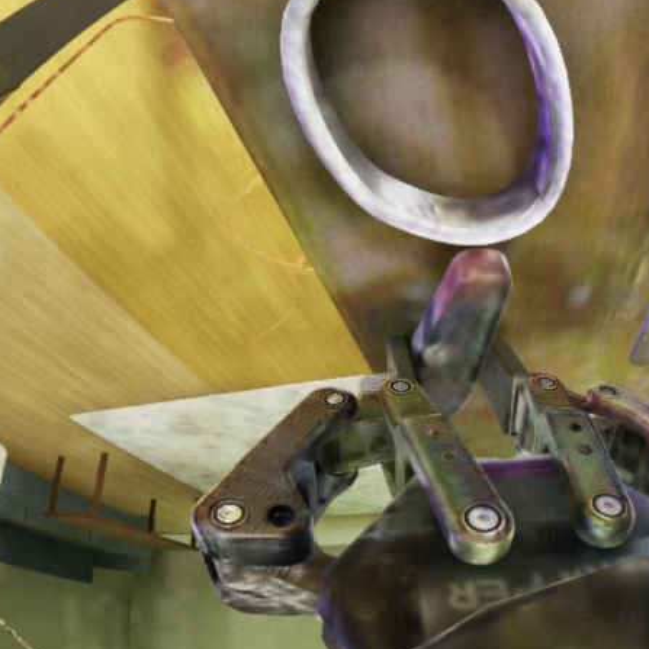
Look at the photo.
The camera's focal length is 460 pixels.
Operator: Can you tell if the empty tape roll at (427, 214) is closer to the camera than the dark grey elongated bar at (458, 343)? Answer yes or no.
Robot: yes
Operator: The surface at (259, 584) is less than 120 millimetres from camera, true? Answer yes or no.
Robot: yes
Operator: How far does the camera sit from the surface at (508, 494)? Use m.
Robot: 0.084 metres
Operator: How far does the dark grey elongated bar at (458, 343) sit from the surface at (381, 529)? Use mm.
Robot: 81 millimetres
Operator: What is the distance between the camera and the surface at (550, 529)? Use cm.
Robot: 7.4 centimetres
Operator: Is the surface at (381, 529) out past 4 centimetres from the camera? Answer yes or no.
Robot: yes
